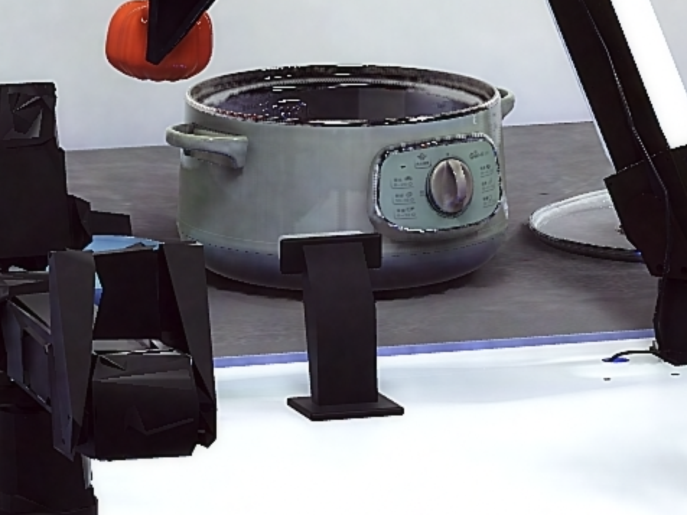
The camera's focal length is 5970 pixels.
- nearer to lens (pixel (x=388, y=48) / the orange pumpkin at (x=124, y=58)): The orange pumpkin at (x=124, y=58).
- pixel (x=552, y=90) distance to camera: 16.8 feet.
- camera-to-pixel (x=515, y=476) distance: 12.6 feet.
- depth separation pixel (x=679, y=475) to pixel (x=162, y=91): 3.9 feet.
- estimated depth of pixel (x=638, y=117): 13.7 feet.
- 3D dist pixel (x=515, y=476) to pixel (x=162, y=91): 4.1 feet.
